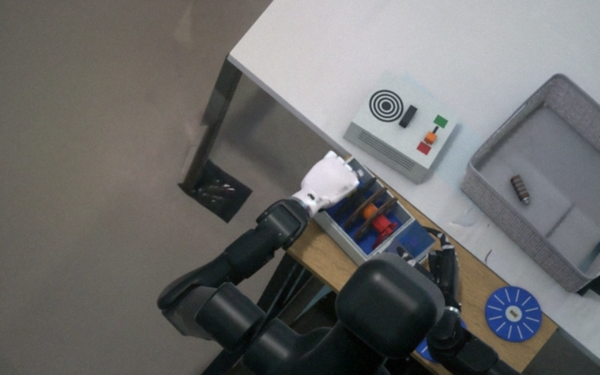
Input: need width of the disc @ (525, 301)
I need it in centimetres. Digits only.
Output: 11
Input: need width of the white box @ (405, 122)
I need it in centimetres. Digits only.
Output: 17
Input: What's the z-distance of the translucent blue container @ (416, 245) from the camera, in centimetres? Digits only.
Output: 444
